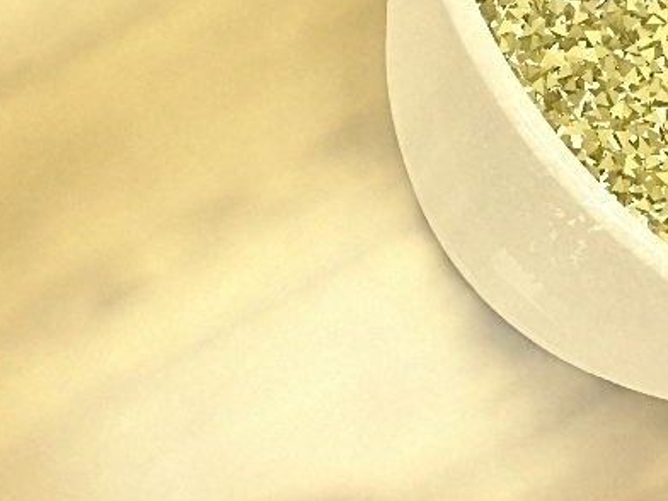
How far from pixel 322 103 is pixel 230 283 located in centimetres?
2.7

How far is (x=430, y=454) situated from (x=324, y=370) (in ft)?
0.057

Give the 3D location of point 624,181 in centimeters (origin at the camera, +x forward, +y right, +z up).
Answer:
(17.9, 3.5, 0.8)

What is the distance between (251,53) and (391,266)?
34 mm

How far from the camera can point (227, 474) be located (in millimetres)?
189

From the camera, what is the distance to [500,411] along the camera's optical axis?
7.48 inches

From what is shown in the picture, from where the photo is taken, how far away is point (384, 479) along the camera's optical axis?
0.189 meters

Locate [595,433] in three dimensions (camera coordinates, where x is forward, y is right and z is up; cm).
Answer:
(18.9, 3.4, -2.4)

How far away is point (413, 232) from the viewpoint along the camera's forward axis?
0.633 feet

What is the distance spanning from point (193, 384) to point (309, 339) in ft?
0.053

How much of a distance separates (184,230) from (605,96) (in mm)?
57

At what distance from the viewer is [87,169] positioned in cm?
19.4

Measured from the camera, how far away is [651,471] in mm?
189

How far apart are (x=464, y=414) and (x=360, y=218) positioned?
29 millimetres

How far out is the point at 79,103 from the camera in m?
0.195

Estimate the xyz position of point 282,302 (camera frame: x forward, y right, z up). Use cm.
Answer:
(19.2, -0.7, -0.7)

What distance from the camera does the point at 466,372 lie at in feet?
0.625

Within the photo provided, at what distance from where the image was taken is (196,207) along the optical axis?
193 mm
